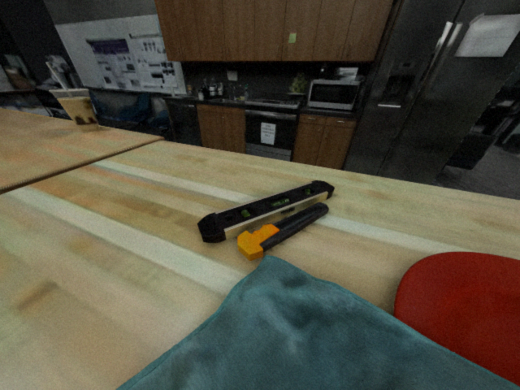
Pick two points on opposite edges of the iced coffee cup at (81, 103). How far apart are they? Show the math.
Actual span ≈ 8.8 cm
Edges: (68, 114), (90, 97)
Apparent span = √((90 − 68)² + (114 − 97)²) = 28 px
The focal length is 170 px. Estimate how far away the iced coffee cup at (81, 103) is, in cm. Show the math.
Depth = focal length × actual span ÷ apparent span = 170 × 8.8 ÷ 28 = 53.4 cm
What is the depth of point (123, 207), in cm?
25.6
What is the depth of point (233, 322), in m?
0.12
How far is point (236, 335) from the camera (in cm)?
10.7
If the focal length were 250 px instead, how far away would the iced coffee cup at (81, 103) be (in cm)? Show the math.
Depth = focal length × actual span ÷ apparent span = 250 × 8.8 ÷ 28 = 78.6 cm
